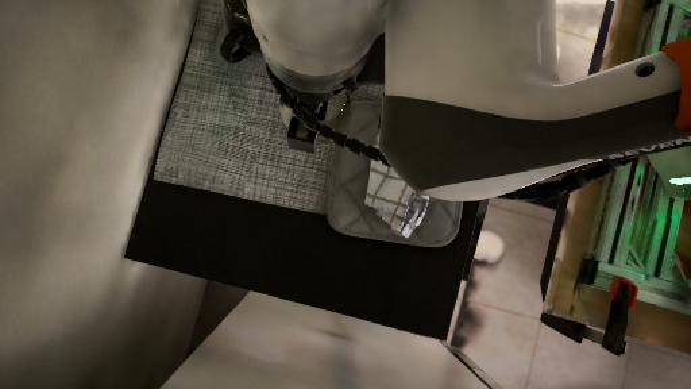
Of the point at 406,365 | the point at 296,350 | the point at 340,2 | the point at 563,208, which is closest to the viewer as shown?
the point at 340,2

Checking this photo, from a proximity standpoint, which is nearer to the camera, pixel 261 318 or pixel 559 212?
pixel 559 212

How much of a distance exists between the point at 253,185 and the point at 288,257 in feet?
0.397

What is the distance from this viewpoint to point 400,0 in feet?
0.817

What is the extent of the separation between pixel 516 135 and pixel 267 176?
20.94 inches

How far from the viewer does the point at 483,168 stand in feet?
0.740

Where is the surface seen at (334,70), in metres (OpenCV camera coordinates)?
(-0.008, -0.083, 0.312)

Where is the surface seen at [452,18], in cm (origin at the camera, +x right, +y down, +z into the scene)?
(5.2, -8.6, 22.7)

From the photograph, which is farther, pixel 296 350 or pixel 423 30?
pixel 296 350

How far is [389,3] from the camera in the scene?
26.2 centimetres

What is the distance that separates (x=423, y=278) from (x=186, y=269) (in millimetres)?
357

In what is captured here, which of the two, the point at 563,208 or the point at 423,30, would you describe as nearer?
the point at 423,30

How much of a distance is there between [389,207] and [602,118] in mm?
459

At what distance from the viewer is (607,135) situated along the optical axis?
197 mm

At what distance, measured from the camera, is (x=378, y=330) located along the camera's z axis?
4.356 feet

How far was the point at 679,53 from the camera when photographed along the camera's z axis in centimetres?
18.0

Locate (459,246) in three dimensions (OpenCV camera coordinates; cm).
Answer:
(17.7, 8.1, 72.4)

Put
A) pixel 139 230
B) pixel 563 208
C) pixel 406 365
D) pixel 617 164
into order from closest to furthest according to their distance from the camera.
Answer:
1. pixel 617 164
2. pixel 139 230
3. pixel 563 208
4. pixel 406 365

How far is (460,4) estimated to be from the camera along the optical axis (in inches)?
8.90

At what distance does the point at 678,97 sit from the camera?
181 millimetres

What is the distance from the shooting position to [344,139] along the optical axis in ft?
1.113

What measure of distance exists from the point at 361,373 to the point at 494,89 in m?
0.754

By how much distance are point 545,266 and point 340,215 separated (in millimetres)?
394
